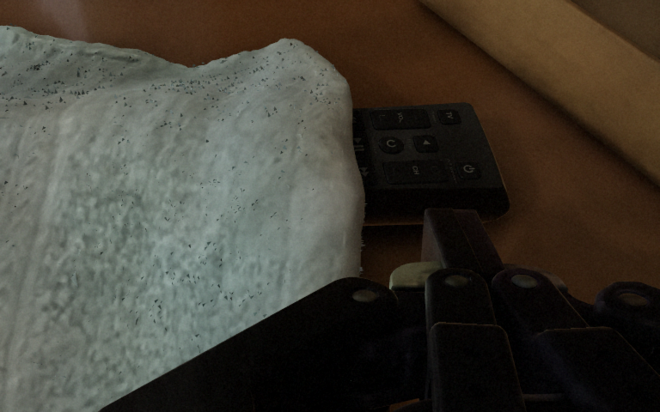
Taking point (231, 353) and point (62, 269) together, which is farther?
point (62, 269)

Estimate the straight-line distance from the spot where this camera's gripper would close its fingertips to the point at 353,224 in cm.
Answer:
3.0

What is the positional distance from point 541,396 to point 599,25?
0.664 feet

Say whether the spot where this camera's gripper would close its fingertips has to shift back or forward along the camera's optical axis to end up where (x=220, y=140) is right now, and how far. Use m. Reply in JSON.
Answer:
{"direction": "forward", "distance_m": 0.035}

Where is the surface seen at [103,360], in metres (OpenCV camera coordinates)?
(-0.063, 0.043, 0.184)

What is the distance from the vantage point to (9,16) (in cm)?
30.4

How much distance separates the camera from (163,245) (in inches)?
7.62

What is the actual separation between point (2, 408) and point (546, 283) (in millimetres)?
140

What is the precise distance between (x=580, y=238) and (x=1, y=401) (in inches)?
7.70

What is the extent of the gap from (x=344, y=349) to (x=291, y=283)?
0.200ft

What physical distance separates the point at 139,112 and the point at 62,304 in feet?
0.22

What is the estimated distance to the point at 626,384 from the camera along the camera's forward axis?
0.09 metres

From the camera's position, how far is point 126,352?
18.6cm

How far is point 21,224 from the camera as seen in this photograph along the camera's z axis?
0.19 meters

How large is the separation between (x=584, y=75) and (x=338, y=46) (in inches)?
4.29

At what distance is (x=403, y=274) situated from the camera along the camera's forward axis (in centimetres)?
13.8

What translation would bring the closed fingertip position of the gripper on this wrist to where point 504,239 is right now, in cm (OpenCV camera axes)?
(3.3, 0.2, 6.9)

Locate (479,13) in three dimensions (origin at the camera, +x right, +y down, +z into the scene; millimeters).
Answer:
(69, -89, 304)

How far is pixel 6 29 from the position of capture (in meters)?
0.29

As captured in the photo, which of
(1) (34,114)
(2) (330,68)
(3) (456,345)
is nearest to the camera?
(3) (456,345)

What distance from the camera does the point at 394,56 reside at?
0.31m

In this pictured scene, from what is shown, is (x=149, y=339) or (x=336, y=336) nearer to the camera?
(x=336, y=336)

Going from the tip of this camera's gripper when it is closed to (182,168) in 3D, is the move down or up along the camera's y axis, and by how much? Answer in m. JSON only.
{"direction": "up", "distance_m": 0.021}

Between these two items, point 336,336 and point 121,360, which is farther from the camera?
point 121,360

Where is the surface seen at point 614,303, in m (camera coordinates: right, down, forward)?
(0.050, 0.017, 0.117)

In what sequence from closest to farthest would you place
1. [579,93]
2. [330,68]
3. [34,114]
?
[34,114], [330,68], [579,93]

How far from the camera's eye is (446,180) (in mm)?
219
